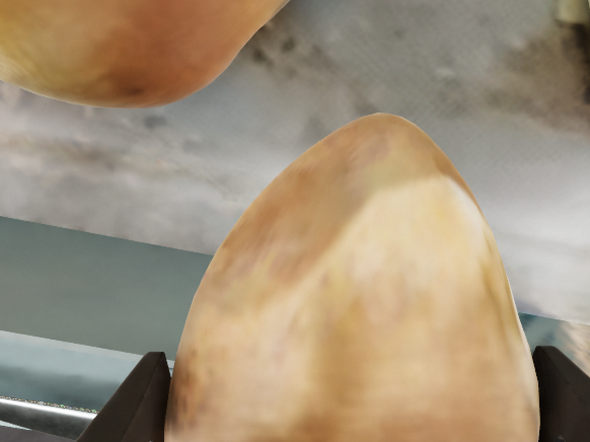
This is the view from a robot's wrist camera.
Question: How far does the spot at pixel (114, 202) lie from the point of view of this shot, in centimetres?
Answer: 22.5cm

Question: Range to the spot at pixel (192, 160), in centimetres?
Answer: 21.3cm

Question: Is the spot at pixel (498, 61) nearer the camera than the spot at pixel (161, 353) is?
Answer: Nope

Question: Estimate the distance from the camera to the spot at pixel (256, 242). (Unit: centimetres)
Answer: 9.3cm

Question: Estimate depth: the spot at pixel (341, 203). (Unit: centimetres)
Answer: 9.0cm

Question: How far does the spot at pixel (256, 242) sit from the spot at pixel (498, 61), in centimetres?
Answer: 13.2cm

